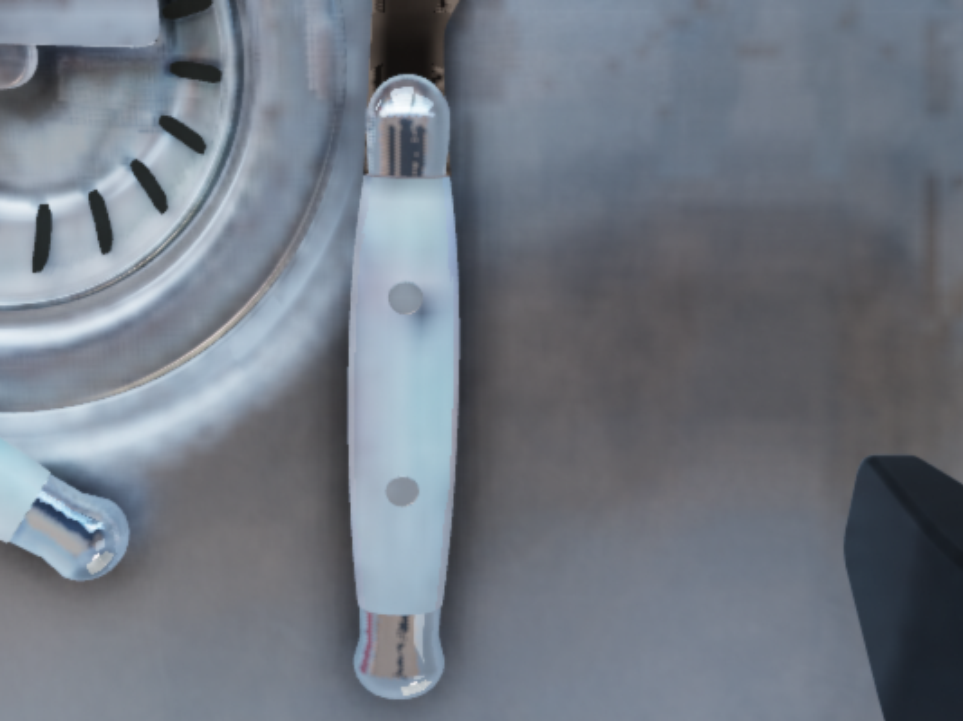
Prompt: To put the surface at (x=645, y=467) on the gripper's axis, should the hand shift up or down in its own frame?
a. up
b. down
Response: b. down

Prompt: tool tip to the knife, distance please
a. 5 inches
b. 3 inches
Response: b. 3 inches

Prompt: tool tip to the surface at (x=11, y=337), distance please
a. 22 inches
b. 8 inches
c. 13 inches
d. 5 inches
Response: d. 5 inches

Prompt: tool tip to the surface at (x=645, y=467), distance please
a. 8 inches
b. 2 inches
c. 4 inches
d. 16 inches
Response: c. 4 inches

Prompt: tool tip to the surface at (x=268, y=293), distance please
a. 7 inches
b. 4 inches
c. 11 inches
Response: b. 4 inches

